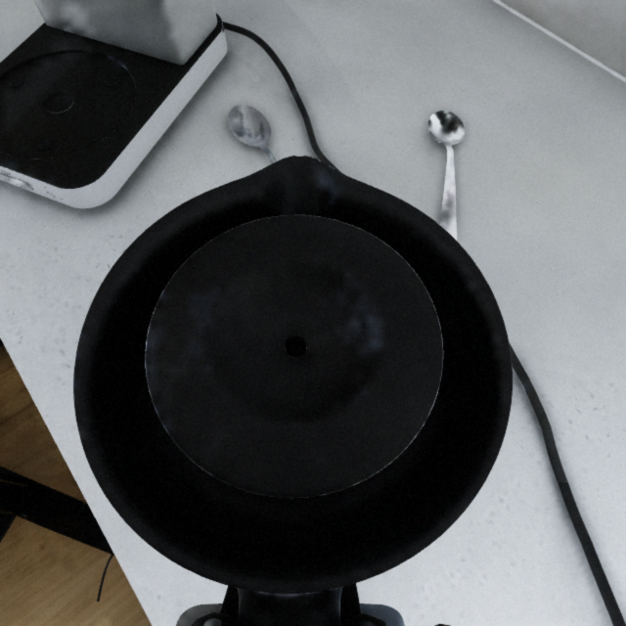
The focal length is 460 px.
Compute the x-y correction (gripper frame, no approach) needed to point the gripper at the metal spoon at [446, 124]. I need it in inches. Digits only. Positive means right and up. [5.5, 11.4]
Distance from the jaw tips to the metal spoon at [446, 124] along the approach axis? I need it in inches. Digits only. 11.2
